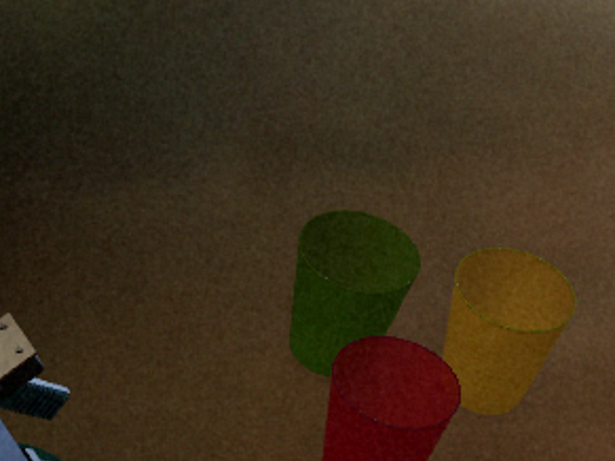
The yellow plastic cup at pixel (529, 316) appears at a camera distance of 1.51 m.
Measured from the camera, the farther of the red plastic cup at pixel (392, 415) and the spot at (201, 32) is the spot at (201, 32).
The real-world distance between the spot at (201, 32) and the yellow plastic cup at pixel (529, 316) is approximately 0.37 m.
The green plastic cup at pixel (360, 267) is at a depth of 1.51 m.
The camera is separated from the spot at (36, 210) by 1.56 m.
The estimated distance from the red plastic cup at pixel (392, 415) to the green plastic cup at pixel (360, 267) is 0.11 m.
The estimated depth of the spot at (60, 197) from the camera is 1.57 m.
